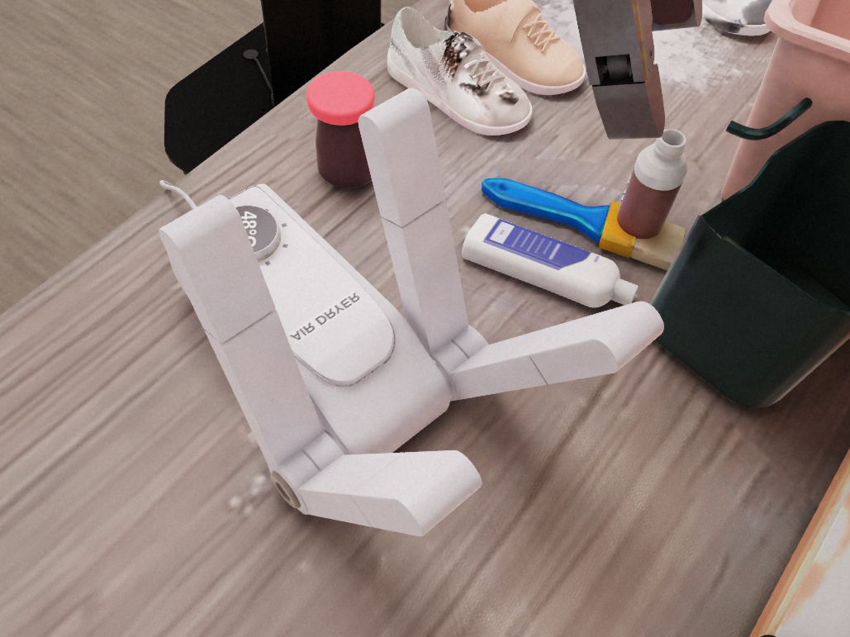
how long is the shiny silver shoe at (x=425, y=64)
154 millimetres
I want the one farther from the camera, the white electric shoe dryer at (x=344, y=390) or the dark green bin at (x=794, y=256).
The dark green bin
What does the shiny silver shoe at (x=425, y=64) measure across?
68 millimetres
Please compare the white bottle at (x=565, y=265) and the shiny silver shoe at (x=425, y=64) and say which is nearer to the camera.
The white bottle
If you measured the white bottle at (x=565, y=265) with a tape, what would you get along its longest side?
124 millimetres
